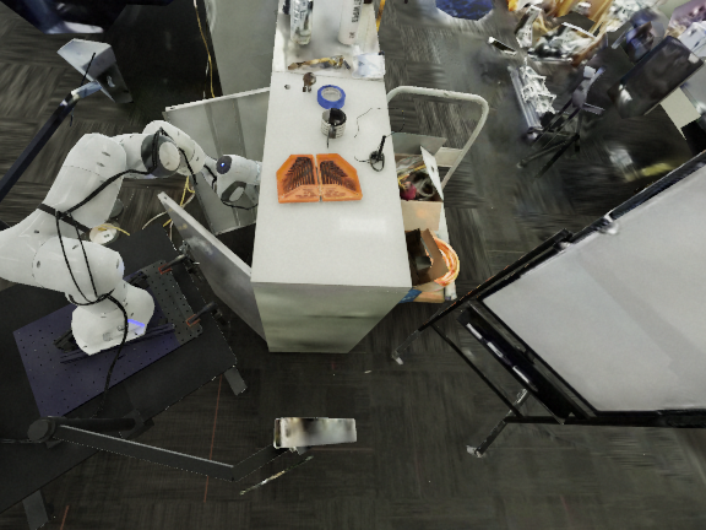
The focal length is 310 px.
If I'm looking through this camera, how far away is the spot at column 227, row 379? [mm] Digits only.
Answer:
1574
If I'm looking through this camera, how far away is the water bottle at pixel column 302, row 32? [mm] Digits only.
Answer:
1281
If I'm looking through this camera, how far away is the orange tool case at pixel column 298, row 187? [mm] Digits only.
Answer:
972
